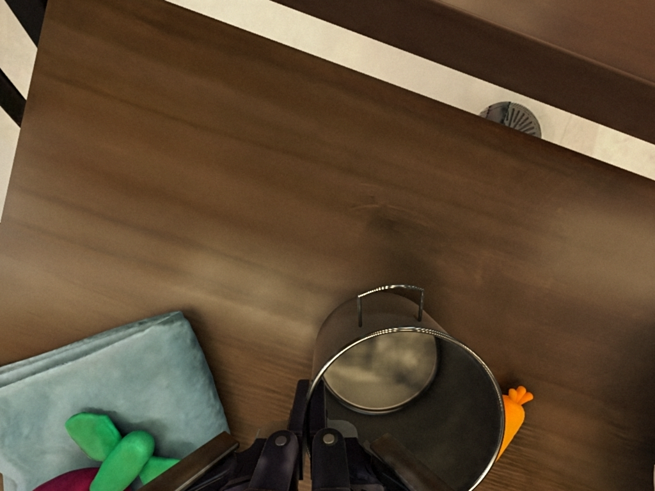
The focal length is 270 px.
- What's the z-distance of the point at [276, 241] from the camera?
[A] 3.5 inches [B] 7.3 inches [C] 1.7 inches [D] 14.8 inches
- [B]
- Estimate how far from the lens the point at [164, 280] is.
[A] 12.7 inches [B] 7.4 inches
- [B]
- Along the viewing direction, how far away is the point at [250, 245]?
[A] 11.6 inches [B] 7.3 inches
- [B]
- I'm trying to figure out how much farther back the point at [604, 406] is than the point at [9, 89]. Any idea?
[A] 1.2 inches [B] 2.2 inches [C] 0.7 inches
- [A]
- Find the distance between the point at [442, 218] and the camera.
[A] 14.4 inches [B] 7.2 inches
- [B]
